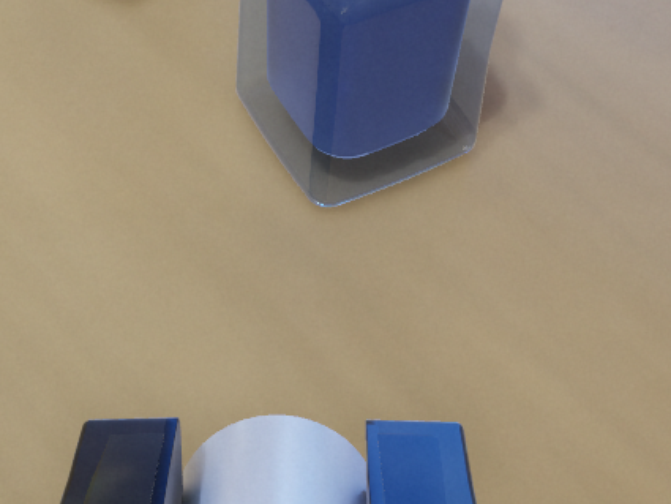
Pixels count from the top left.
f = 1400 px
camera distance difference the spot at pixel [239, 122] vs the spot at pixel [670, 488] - 3.0cm.
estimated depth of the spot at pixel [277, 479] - 10.8cm.
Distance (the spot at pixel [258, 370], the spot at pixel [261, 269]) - 1.5cm.
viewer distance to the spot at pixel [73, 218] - 18.4cm.
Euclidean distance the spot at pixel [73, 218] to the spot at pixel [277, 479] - 8.5cm.
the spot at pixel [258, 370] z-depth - 17.2cm.
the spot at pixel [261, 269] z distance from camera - 18.1cm.
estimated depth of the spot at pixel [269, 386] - 17.1cm.
